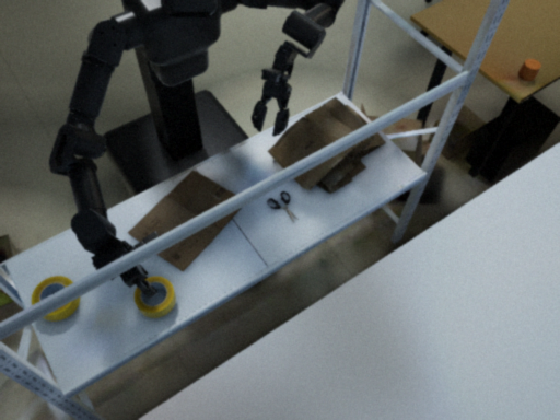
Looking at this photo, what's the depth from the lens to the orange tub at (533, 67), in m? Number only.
1.87

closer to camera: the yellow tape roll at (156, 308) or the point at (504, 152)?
yellow tape roll at (156, 308)

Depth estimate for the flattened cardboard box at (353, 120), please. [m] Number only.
1.86

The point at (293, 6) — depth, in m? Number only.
1.70

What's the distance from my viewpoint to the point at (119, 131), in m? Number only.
2.31

